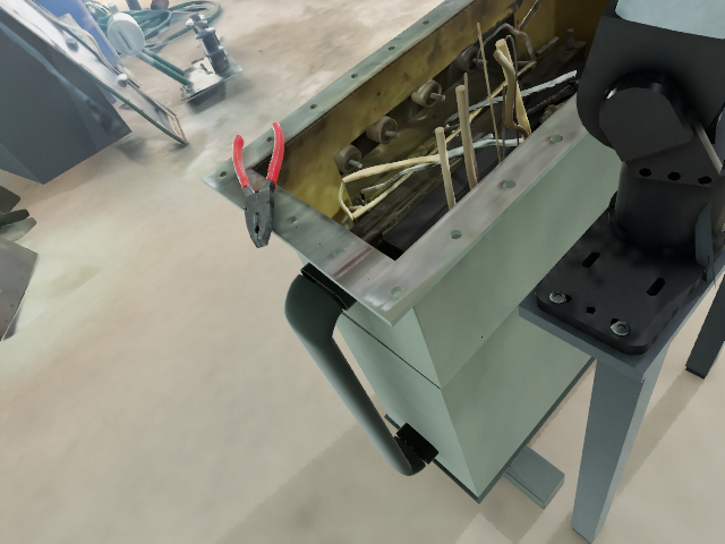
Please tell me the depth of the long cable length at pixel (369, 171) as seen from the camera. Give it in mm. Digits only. 602
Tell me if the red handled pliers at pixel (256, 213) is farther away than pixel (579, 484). no
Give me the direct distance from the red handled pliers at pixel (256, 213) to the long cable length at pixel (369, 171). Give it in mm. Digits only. 179
